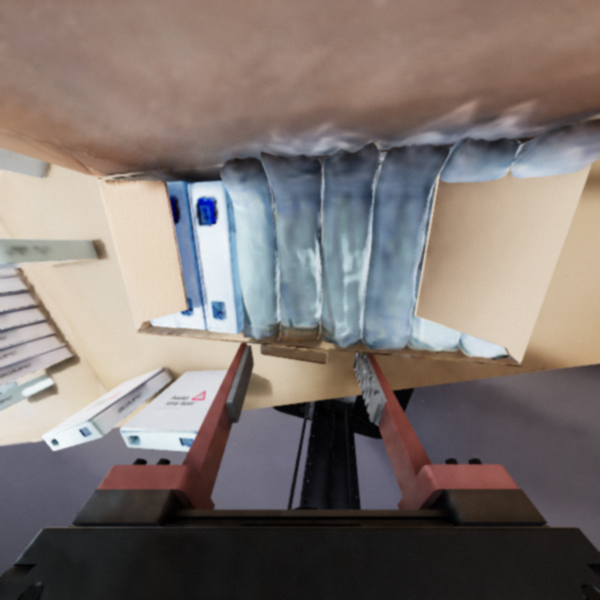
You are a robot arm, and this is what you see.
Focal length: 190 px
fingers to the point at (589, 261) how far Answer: 23cm away.
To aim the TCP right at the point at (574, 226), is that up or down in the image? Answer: Nudge it up.
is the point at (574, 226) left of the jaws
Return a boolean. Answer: false
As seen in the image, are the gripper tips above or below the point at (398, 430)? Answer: The gripper tips appear above the point at (398, 430) in the image.
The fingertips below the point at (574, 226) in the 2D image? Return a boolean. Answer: True.
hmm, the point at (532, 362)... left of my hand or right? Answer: That's right.
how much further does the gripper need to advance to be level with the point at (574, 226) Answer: 6cm or so.
